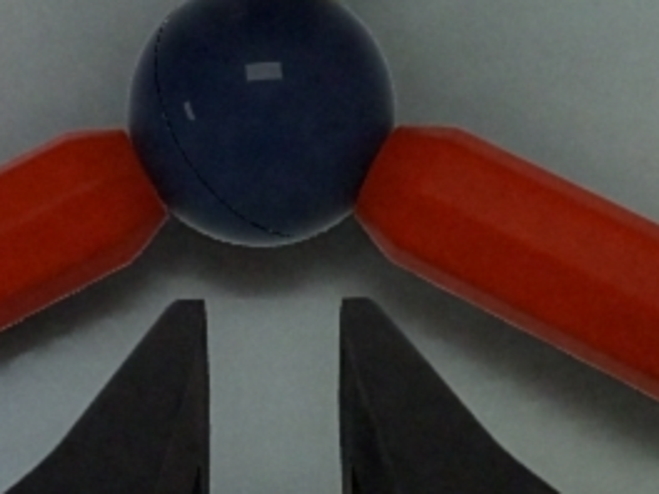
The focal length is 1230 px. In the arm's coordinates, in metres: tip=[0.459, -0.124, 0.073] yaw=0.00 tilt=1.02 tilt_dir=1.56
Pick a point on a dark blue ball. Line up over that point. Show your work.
Dark blue ball: at (300, 125)
Where the gripper would land: (271, 470)
Error right in the image ≈ 0.004 m
Error up in the image ≈ 0.032 m
Image right, in the arm's axes = (cos(yaw), sin(yaw)) = (cos(0.00), sin(0.00)) = (1.000, 0.000)
Image up, in the arm's axes = (-sin(yaw), cos(yaw)) = (0.000, 1.000)
Move = error right × image right + error up × image up = 0.004 × (1.000, 0.000) + 0.032 × (0.000, 1.000) = (0.004, 0.032) m
Target = tip + move = (0.459, -0.124) + (0.004, 0.032) = (0.463, -0.092) m
Length of the move = √(0.004² + 0.032²) = 0.032 m
Lined up before the move (within 0.02 m)? 0.032 ≥ 0.02, so no
